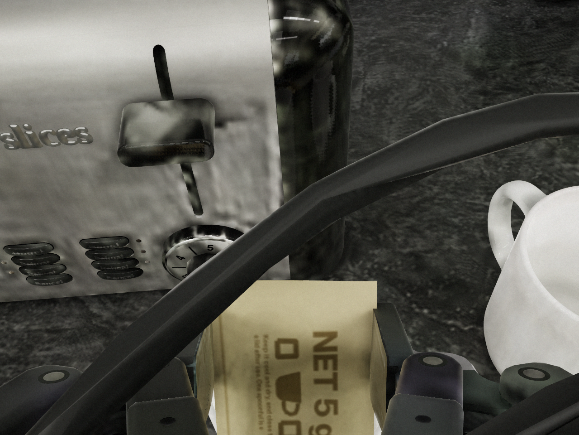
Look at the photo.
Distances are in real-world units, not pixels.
(1) what is distance between the spot at x=76, y=60 and the spot at x=102, y=75
Solution: 0.010 m
(2) Is it the spot at x=483, y=317 or the spot at x=198, y=67 that's closer to the camera?
A: the spot at x=483, y=317
B: the spot at x=198, y=67
Solution: B
(3) Less than 0.4 m from the camera: is that where the spot at x=180, y=138 is?
A: Yes
B: No
Solution: A
(4) Please tell me the depth of the spot at x=102, y=75 as seen from the camera.
A: 0.230 m
B: 0.134 m
Solution: A
